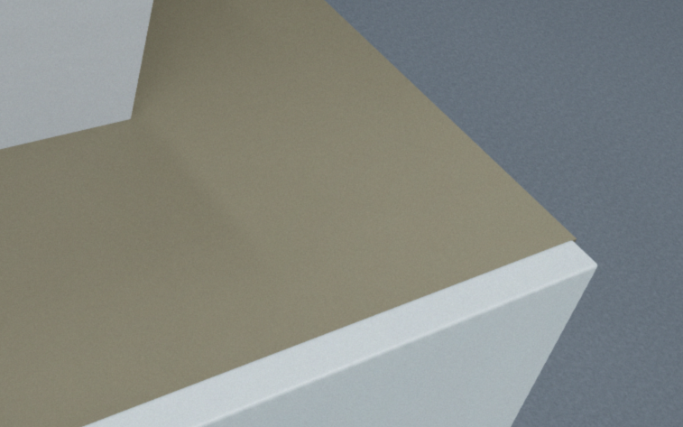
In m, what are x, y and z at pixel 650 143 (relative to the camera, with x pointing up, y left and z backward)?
(0.069, -0.305, -1.292)

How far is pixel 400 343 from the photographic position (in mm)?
339

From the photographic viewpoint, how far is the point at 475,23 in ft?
4.527

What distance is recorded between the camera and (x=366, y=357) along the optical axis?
0.332 m

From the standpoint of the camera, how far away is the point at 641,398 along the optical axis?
3.328 ft

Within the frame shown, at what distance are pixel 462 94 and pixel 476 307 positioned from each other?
929 millimetres

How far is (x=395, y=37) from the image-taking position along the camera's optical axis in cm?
131.8

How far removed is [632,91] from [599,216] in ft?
0.759

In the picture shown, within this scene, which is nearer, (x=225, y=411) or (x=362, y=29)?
(x=225, y=411)

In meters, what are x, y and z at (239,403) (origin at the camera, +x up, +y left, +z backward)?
(-0.045, 0.024, -0.309)

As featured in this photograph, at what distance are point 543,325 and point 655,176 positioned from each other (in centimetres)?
89.6

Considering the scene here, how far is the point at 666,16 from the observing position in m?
1.503

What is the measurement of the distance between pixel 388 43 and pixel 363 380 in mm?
992

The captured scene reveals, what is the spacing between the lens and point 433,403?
0.378 m

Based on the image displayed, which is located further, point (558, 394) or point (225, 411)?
point (558, 394)

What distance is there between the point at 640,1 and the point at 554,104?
28.7 centimetres

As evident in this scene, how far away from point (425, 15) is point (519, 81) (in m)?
0.128

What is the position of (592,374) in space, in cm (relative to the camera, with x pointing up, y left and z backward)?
(-12.6, -19.7, -102.0)

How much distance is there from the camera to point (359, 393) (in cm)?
34.2

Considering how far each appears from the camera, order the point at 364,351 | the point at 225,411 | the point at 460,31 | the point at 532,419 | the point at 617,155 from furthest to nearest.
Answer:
1. the point at 460,31
2. the point at 617,155
3. the point at 532,419
4. the point at 364,351
5. the point at 225,411

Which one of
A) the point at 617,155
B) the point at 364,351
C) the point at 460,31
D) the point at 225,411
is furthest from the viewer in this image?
the point at 460,31

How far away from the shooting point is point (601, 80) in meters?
1.358

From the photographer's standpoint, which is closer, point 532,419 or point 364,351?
point 364,351
